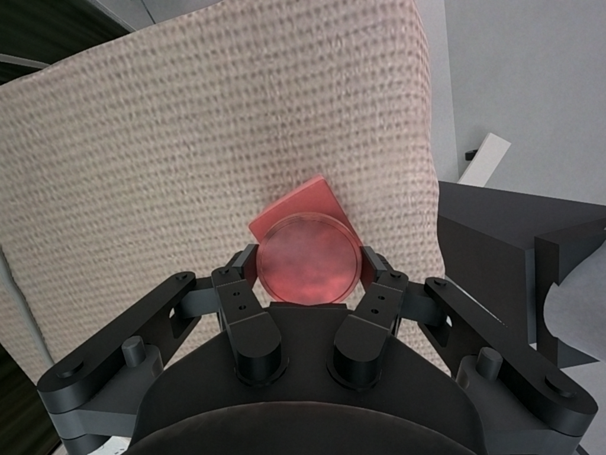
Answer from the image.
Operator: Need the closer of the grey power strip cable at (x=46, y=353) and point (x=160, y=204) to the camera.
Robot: Point (x=160, y=204).
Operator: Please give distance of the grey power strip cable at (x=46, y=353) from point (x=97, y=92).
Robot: About 0.367 m.
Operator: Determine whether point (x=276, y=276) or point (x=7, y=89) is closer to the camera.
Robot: Point (x=276, y=276).
